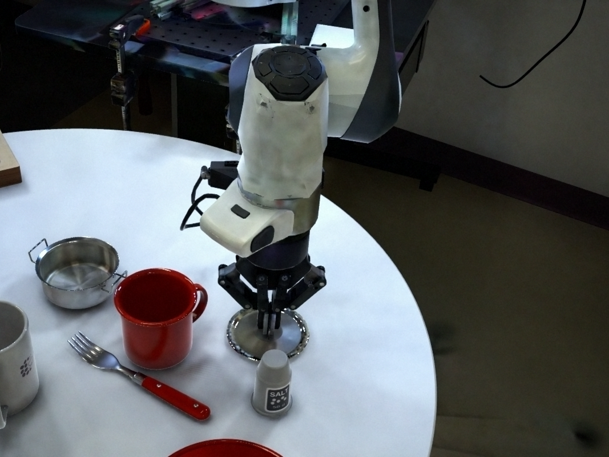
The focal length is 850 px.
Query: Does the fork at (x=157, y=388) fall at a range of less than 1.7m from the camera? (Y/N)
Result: Y
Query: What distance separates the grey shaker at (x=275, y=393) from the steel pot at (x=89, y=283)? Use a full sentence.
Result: The Euclidean distance from the grey shaker at (x=275, y=393) to the steel pot at (x=89, y=283) measures 0.309m.
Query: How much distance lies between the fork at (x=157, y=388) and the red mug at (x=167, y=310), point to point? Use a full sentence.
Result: The distance of the fork at (x=157, y=388) from the red mug at (x=167, y=310) is about 0.111m.
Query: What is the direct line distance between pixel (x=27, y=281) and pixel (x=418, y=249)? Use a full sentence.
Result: Going straight from pixel (x=27, y=281) to pixel (x=418, y=249) covers 1.428m.
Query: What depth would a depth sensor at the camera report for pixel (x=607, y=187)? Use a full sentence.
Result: From the lens, pixel (x=607, y=187) is about 2.412m away.
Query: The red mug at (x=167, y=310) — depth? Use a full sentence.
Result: The range from the camera to the red mug at (x=167, y=310) is 1.011m.
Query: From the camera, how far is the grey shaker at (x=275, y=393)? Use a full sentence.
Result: The image puts the grey shaker at (x=275, y=393) at a depth of 0.906m.
